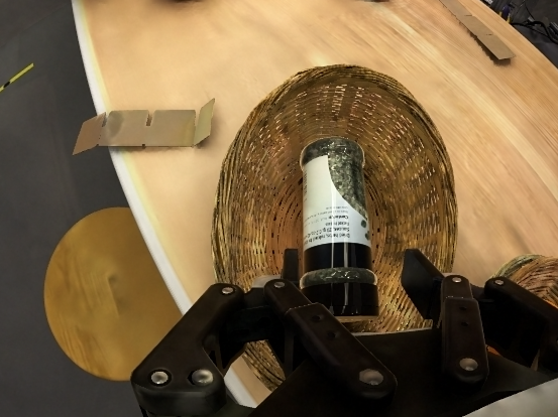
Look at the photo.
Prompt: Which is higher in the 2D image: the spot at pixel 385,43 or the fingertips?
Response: The spot at pixel 385,43

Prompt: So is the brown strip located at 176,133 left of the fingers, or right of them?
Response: Left

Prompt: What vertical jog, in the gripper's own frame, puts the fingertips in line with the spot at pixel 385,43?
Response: Up: 171 mm

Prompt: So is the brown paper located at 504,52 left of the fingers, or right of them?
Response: Right

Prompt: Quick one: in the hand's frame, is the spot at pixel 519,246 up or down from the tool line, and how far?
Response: Down: 34 mm

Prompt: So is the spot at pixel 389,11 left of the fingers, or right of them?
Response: Right

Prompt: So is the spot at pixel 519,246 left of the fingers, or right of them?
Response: Right

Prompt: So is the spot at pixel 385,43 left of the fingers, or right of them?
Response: Right

